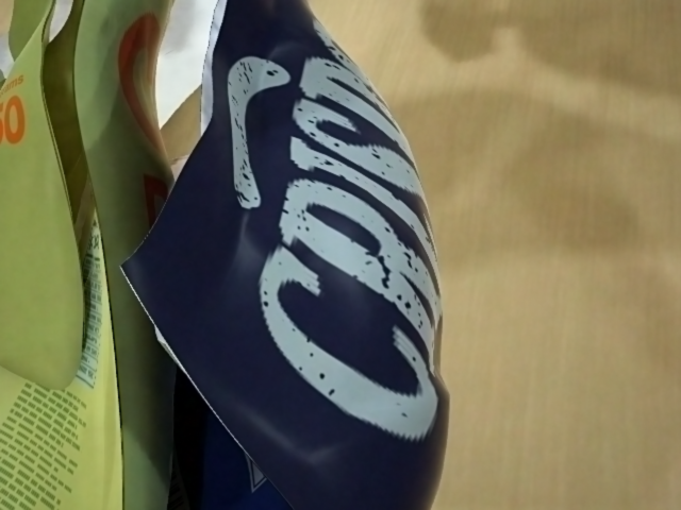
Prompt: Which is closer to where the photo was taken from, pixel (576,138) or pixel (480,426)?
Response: pixel (480,426)

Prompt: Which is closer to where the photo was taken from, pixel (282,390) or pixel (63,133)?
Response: pixel (282,390)

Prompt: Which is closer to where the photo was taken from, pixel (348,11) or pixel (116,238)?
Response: pixel (116,238)

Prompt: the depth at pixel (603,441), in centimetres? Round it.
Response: 68

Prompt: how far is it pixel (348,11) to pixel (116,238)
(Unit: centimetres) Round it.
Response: 49

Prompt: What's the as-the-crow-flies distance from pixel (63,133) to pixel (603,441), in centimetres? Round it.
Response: 27

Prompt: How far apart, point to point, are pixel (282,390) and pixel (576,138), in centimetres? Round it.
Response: 48

